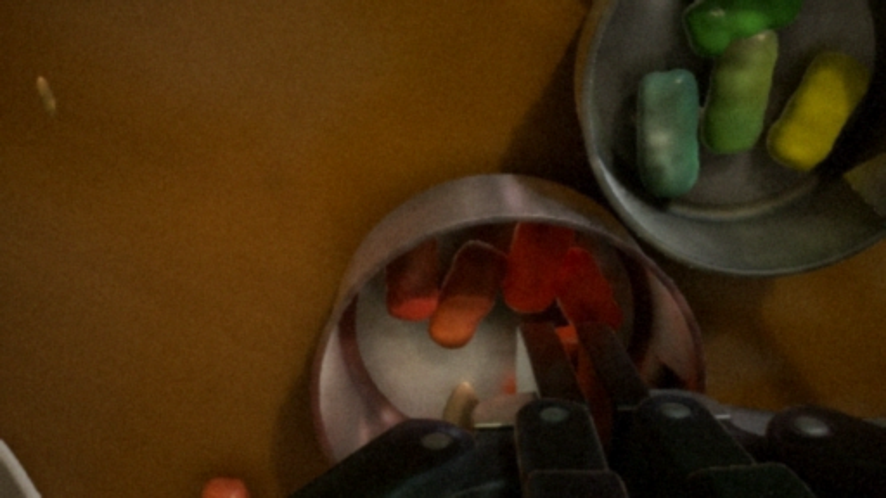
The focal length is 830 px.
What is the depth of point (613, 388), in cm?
13.8
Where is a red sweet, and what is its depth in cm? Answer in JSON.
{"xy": [584, 284], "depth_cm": 16.8}
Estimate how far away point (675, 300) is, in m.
0.145
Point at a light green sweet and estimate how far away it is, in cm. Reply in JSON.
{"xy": [741, 57], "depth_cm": 15.0}
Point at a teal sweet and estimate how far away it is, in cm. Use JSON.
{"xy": [665, 90], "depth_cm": 15.1}
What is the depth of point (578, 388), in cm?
13.8
